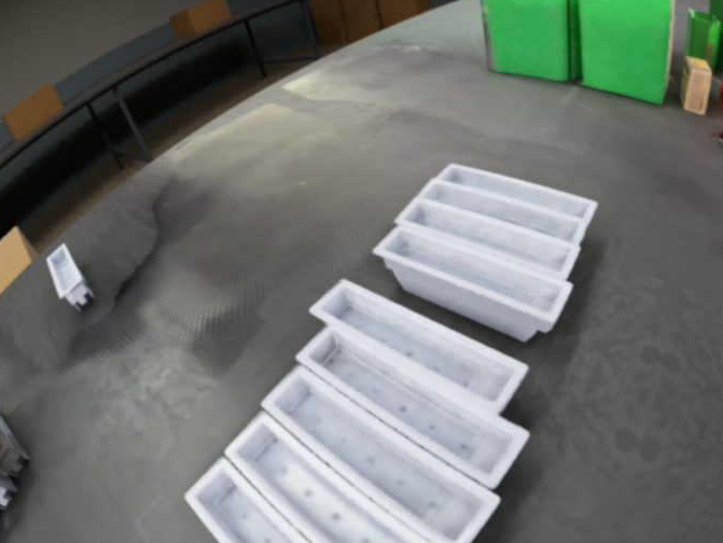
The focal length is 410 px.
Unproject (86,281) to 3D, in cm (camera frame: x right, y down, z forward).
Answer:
(-34.8, 1.1, 43.5)

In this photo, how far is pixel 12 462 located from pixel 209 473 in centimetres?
22.6

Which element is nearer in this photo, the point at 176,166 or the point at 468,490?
the point at 468,490

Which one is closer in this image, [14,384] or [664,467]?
[664,467]

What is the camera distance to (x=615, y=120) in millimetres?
436

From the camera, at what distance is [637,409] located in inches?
7.73

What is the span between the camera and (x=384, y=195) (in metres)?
0.41

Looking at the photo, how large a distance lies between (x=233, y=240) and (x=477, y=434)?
12.38 inches

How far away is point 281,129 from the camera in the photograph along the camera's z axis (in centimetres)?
60.5

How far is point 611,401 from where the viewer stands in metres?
0.21

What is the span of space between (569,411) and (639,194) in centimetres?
24.6

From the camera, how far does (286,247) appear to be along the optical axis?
0.38 meters

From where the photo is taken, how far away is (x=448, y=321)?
0.28 meters

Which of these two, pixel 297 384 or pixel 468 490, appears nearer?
pixel 468 490

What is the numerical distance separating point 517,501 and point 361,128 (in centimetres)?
48.6

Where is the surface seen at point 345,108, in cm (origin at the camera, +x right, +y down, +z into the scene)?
(-2.6, -25.9, 61.1)

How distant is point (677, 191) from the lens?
319 mm
